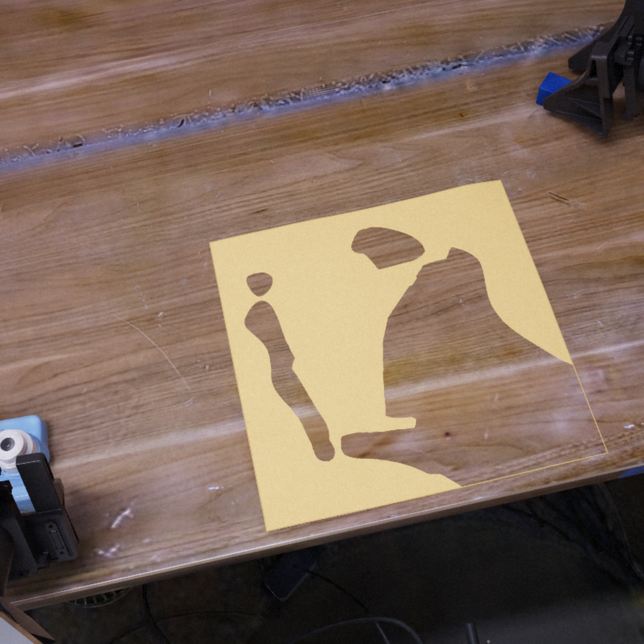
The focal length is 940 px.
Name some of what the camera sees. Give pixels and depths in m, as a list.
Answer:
- pale yellow sheet (324,292): 0.904 m

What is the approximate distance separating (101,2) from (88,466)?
0.575m

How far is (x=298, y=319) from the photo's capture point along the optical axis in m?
0.891

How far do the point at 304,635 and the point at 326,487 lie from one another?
51.4 centimetres

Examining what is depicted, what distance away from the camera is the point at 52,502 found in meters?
0.716

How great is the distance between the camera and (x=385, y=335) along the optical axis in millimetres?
879

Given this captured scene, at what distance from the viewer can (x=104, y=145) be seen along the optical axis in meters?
1.003

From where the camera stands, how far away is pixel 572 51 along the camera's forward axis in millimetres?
1031

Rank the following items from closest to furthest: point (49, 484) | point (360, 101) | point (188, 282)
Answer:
point (49, 484), point (188, 282), point (360, 101)

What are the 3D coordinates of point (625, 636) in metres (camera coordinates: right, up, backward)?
(0.507, -0.525, -1.566)

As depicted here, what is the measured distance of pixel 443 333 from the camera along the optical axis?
0.877m

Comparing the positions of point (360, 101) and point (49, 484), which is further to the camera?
point (360, 101)

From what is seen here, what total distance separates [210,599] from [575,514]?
656 millimetres

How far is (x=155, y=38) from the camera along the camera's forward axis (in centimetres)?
107.2

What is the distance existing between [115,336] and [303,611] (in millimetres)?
882

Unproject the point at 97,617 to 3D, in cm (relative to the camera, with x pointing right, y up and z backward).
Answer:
(-38.8, -51.2, -162.5)

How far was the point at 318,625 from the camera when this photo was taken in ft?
5.250

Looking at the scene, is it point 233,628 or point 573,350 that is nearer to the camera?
point 573,350
